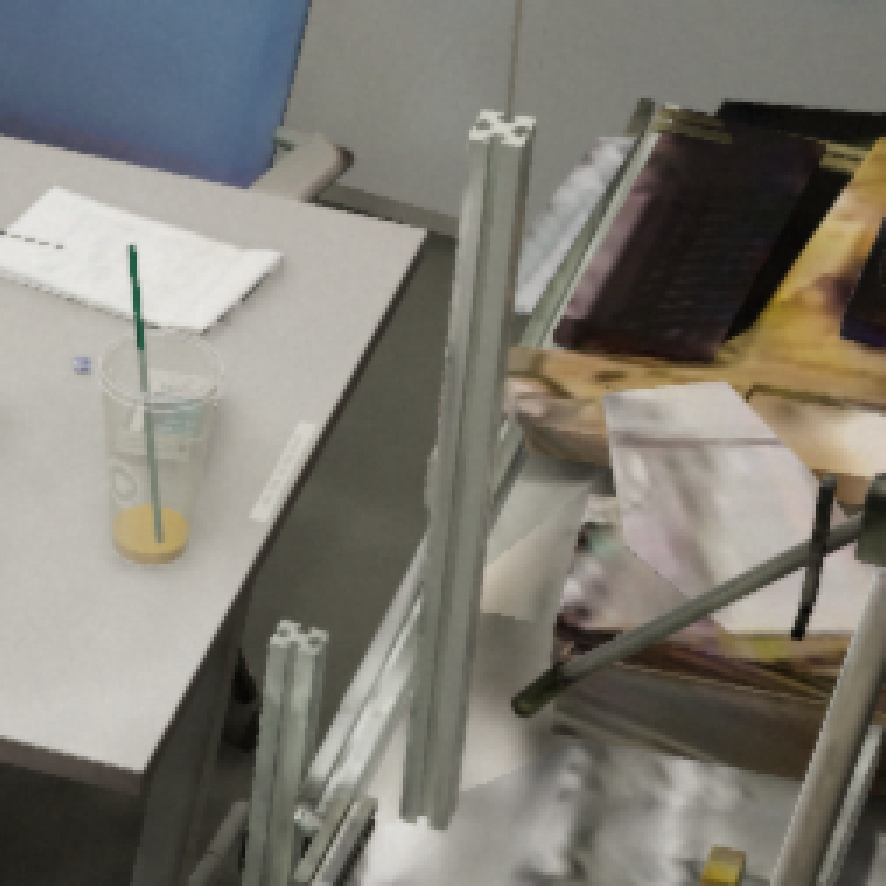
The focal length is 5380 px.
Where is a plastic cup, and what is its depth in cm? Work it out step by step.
Pixel: (134, 439)
Endpoints: (109, 477), (199, 482)
Size in pixels = √((199 - 109)² + (482 - 477)²) = 90 px
Actual size ≈ 6.9 cm
Depth = focal length × actual size / size in pixels = 5380 × 6.9 / 90 = 412.5 cm
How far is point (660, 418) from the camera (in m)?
4.178
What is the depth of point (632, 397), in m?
4.198
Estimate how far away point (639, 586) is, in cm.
401.8
